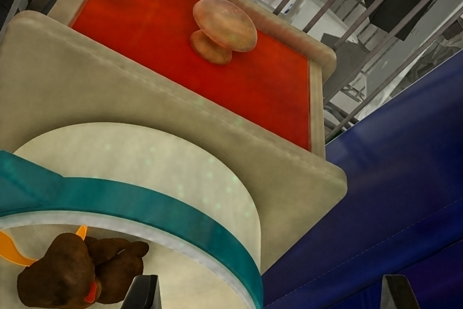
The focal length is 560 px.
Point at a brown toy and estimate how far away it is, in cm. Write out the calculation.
Location: (108, 269)
Endpoints: (21, 272), (143, 264)
Span in pixels = √((143 - 21)² + (272 - 264)²) = 122 px
Actual span ≈ 5.3 cm
Distance = focal length · actual span / span in pixels = 560 · 5.3 / 122 = 24.3 cm
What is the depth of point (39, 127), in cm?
23.1
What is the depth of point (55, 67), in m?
0.211
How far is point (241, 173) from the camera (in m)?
0.243
